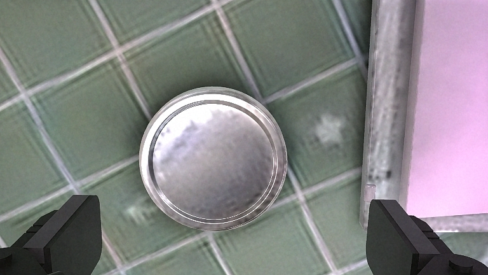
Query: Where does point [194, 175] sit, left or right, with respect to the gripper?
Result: For point [194, 175], it's left.
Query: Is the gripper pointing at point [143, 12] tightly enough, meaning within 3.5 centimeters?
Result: nope
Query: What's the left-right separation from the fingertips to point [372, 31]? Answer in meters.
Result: I'd say 0.059 meters right.
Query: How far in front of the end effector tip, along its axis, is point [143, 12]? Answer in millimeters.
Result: That'd be 70 millimeters.
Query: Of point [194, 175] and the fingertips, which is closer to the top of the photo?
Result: Point [194, 175] is closer to the top edge than the fingertips.
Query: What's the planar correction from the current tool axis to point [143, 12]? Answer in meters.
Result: Shift 0.041 meters left and 0.066 meters up.
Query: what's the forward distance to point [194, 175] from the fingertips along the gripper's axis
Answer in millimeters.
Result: Something like 56 millimeters.
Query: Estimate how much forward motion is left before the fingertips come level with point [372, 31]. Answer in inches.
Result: 2.6 inches more.
